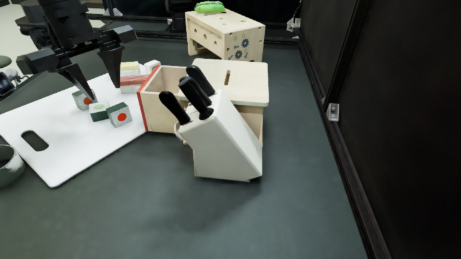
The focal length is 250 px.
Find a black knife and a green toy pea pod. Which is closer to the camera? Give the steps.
Black knife: pixel (179, 112), depth ≈ 34.8 cm
Green toy pea pod: pixel (201, 10), depth ≈ 70.8 cm
Comparison: 34.8 < 70.8
Closer to the camera: black knife
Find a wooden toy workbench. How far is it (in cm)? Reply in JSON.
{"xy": [218, 31], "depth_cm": 61.7}
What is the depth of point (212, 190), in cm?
40.4
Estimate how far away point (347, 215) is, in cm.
37.5
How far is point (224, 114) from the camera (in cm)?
36.1
